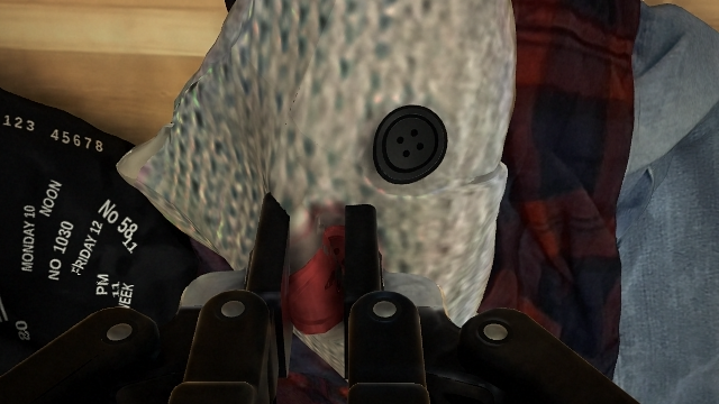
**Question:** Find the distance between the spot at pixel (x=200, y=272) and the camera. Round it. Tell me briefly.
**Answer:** Roughly 17 inches from the viewpoint.

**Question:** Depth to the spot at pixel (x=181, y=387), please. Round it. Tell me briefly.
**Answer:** 5 inches or so.

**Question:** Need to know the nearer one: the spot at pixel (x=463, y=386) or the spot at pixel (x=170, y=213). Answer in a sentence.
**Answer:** Pretty sure it's the spot at pixel (x=463, y=386).

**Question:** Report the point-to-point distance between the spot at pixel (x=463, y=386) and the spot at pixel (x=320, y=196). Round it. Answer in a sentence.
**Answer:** My estimate is 2 inches.

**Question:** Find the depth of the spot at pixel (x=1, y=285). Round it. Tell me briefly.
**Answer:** Around 17 inches.

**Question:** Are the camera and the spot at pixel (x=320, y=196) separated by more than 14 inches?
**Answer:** no

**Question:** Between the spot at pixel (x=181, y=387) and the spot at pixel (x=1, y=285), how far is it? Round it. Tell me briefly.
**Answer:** About 14 inches, straight-line.

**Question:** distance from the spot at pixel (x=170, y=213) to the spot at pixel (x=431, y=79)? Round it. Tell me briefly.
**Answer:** roughly 4 inches

